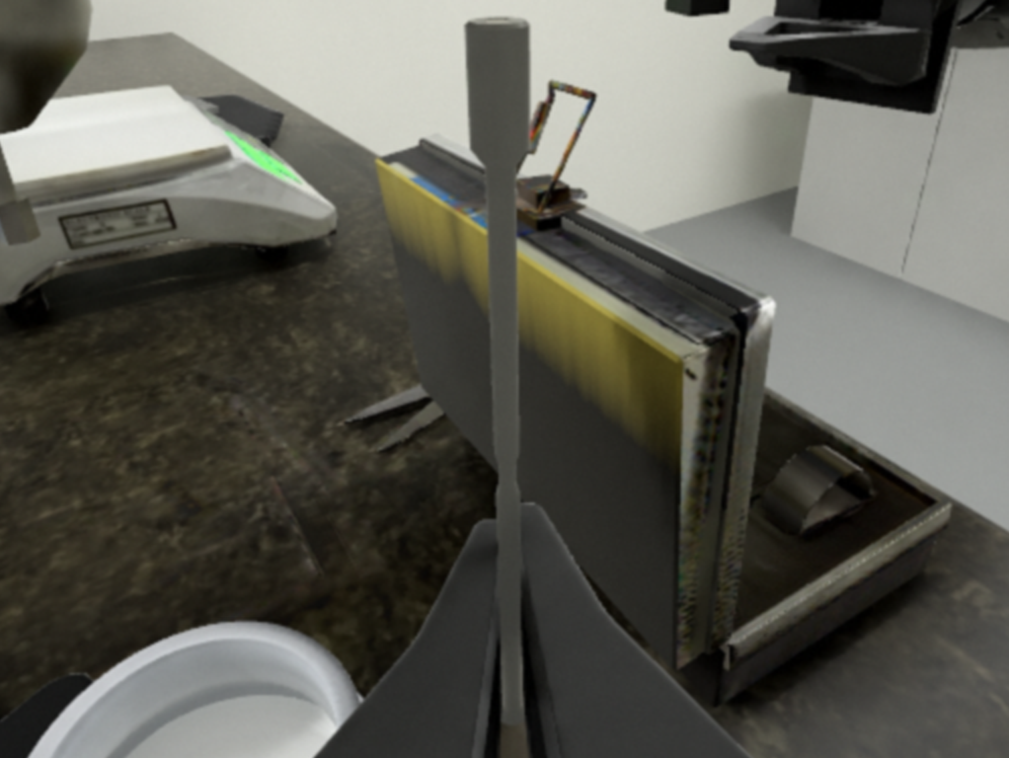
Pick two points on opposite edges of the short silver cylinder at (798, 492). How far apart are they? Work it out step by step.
Physical size ≈ 4.1 cm
Endpoints: (768, 511), (852, 462)
Apparent size = √((852 - 768)² + (511 - 462)²) = 97 px
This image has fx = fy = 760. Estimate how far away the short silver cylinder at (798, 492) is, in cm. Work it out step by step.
Depth = focal length × physical size / apparent size = 760 × 4.1 / 97 = 32.1 cm
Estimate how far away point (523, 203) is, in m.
0.264
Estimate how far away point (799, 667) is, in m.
0.299
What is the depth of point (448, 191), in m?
0.295
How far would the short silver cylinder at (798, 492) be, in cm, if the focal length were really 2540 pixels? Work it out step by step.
Depth = focal length × physical size / apparent size = 2540 × 4.1 / 97 = 107.4 cm
